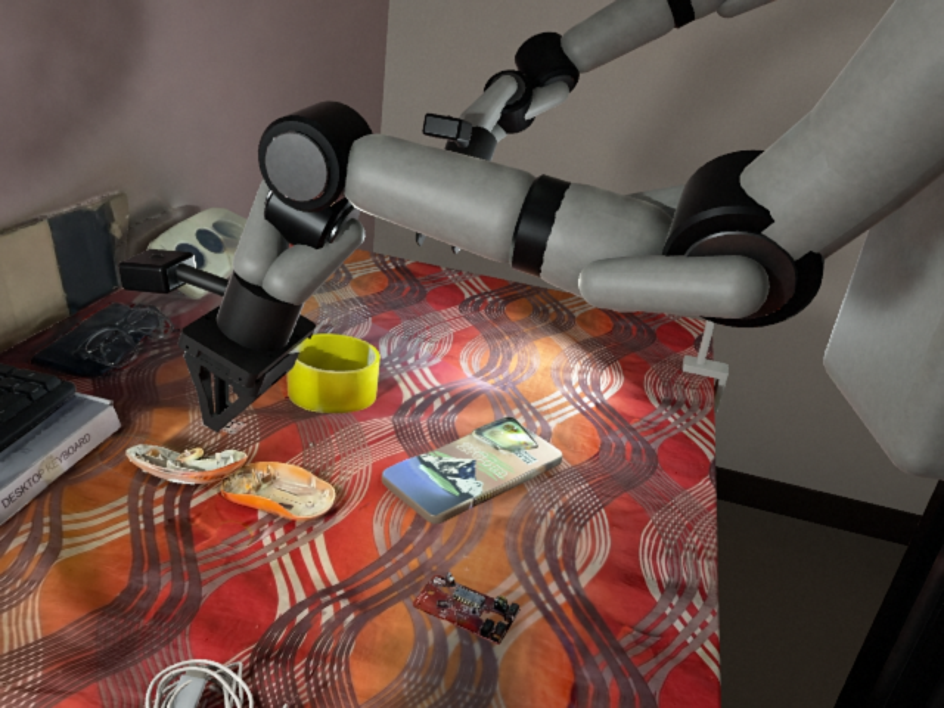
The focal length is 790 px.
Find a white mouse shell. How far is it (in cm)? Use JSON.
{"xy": [192, 474], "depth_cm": 65.6}
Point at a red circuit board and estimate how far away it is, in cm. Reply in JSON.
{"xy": [457, 608], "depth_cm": 58.3}
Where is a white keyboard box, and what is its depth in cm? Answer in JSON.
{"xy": [36, 462], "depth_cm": 64.7}
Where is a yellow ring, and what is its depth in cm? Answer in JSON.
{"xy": [328, 375], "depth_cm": 79.1}
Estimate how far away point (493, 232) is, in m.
0.493
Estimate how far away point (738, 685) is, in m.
1.507
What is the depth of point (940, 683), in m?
0.648
